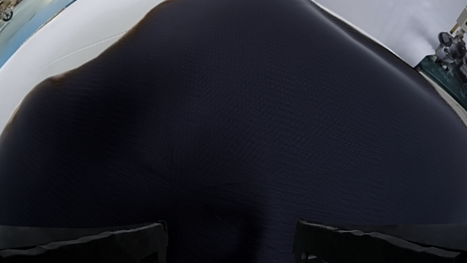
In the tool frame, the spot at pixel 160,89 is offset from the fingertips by 49 millimetres left, 65 millimetres up and 70 millimetres forward.
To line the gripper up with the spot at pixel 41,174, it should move 135 millimetres left and 10 millimetres up.
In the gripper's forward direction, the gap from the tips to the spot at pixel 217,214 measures 23 millimetres.
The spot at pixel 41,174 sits 102 millimetres from the camera.
